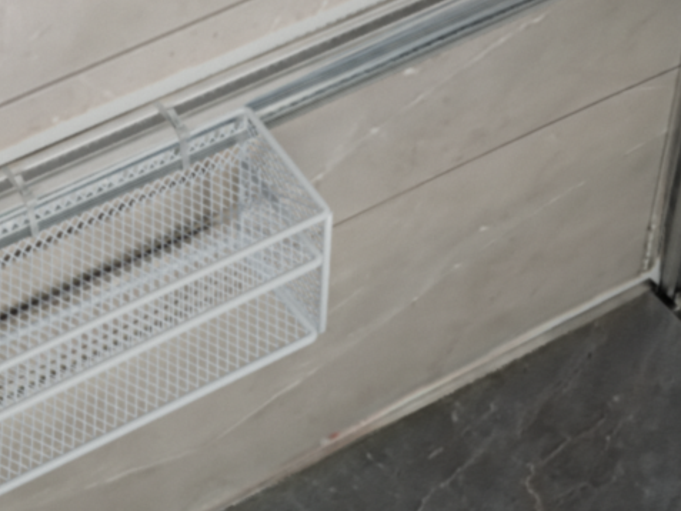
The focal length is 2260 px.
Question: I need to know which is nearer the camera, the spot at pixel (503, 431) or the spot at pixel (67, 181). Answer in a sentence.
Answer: The nearer to the camera, of the spot at pixel (503, 431) and the spot at pixel (67, 181), is the spot at pixel (67, 181).

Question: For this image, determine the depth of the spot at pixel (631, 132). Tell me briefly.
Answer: The spot at pixel (631, 132) sits 1.77 m from the camera.

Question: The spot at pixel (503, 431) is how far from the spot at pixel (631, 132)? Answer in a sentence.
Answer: The spot at pixel (631, 132) and the spot at pixel (503, 431) are 0.26 m apart.

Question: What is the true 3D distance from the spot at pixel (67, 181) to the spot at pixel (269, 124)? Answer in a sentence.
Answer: Measured in 3D, the distance from the spot at pixel (67, 181) to the spot at pixel (269, 124) is 0.15 m.

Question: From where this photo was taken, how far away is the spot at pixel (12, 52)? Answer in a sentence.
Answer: The z-distance from the camera to the spot at pixel (12, 52) is 1.31 m.

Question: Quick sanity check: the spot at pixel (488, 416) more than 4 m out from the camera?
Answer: no

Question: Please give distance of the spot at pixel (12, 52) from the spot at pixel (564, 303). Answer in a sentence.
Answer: The distance separating the spot at pixel (12, 52) and the spot at pixel (564, 303) is roughly 0.69 m.

